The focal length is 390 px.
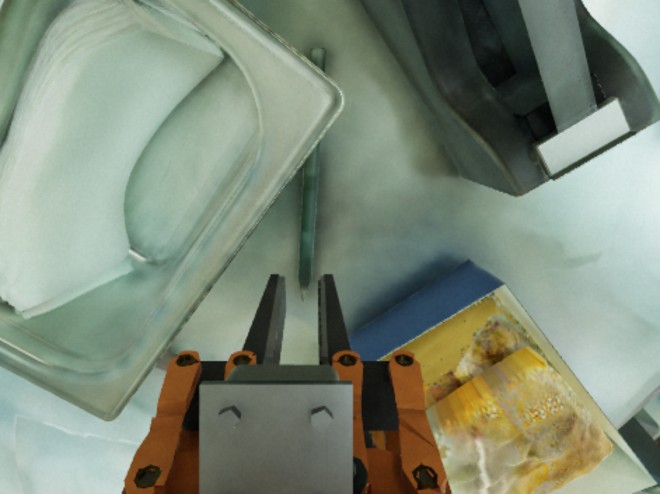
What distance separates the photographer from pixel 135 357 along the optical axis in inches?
6.28

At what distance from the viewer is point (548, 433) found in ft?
0.65

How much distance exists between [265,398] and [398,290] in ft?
0.60

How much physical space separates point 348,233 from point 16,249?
0.16 metres

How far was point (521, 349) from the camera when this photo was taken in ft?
0.70

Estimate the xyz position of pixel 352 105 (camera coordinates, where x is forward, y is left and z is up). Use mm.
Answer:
(200, -11, 72)

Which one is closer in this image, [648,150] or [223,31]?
[223,31]

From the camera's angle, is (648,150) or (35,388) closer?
(648,150)

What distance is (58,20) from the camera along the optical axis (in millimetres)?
123

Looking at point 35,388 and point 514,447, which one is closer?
point 514,447

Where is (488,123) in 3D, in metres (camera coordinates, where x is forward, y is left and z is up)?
(0.150, -0.060, 0.047)

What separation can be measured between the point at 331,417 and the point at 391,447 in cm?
8.0

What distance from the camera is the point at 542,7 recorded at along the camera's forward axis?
0.11m

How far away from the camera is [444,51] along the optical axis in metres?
0.15

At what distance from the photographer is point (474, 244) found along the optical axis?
22.9 centimetres

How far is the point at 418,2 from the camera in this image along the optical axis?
0.13 meters

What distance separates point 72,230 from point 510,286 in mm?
245
